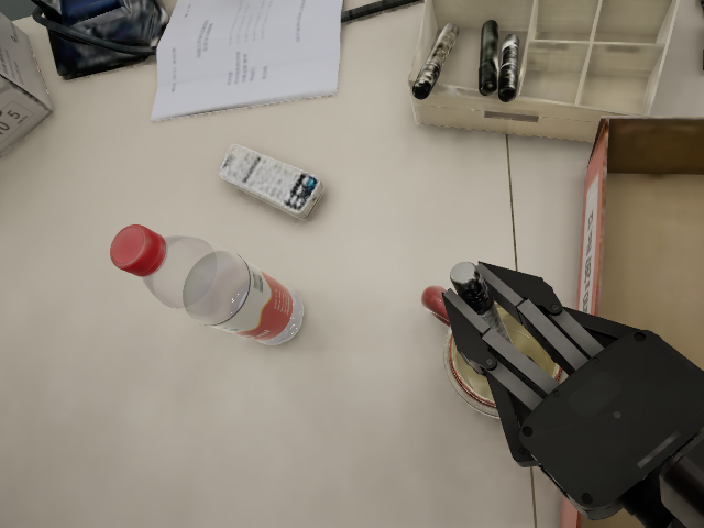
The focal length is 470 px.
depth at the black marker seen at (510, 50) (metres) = 0.452
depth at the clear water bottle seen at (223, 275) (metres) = 0.357
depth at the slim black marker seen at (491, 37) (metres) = 0.463
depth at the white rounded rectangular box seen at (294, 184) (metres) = 0.527
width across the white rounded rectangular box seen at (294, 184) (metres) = 0.051
